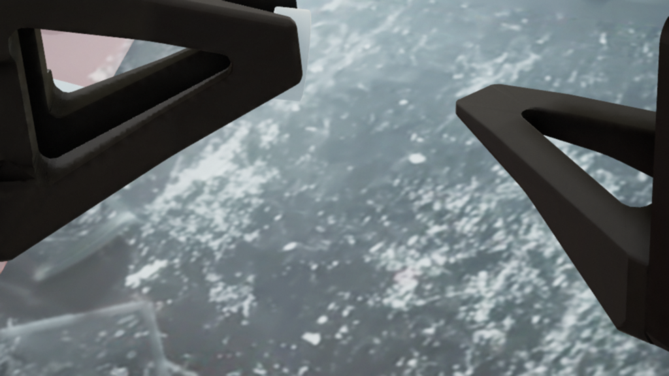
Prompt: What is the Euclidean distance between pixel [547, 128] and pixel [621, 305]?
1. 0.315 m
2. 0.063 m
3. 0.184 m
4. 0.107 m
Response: 2.

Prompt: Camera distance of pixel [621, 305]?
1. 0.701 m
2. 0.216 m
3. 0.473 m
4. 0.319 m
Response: 3.

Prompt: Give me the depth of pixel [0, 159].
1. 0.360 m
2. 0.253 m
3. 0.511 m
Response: 3.

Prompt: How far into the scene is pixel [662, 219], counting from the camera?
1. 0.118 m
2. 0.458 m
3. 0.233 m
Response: 2.

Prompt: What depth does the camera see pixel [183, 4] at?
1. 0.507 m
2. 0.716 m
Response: 1.

